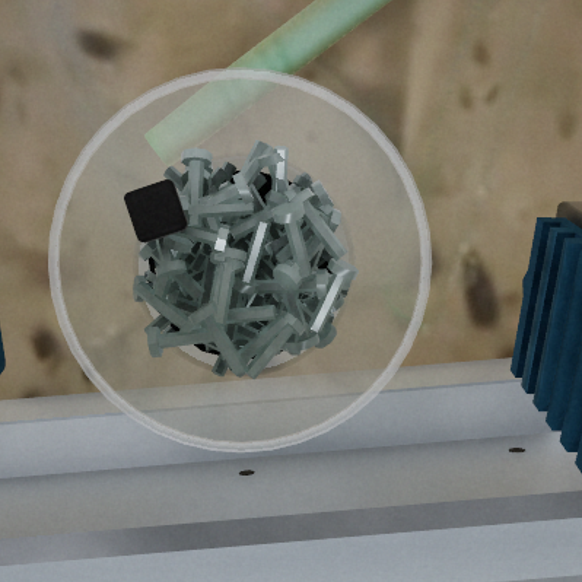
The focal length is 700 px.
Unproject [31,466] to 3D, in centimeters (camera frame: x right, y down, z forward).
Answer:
(-4.3, 2.9, 11.3)

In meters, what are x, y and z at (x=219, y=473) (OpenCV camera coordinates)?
(-0.011, 0.028, 0.107)

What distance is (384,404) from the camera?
0.116 metres

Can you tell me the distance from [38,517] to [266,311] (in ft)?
0.148

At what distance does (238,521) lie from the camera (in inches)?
3.40

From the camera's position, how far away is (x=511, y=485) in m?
0.093

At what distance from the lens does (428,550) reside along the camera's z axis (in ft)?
0.328

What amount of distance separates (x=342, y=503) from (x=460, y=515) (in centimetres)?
1.5

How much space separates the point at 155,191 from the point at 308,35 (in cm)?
4.5

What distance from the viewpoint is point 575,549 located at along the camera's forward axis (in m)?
0.098

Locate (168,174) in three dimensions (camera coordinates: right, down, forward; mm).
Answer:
(-21, -20, 122)

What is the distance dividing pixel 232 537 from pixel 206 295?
4.4 centimetres

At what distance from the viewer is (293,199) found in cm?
11.1

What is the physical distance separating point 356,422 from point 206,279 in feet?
0.113

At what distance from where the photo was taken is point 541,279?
0.266 feet

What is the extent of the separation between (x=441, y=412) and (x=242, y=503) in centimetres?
4.0

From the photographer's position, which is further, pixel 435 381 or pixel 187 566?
pixel 435 381

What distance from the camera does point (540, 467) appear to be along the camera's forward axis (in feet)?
0.325

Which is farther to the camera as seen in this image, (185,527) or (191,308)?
(191,308)

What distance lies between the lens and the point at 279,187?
0.375 ft
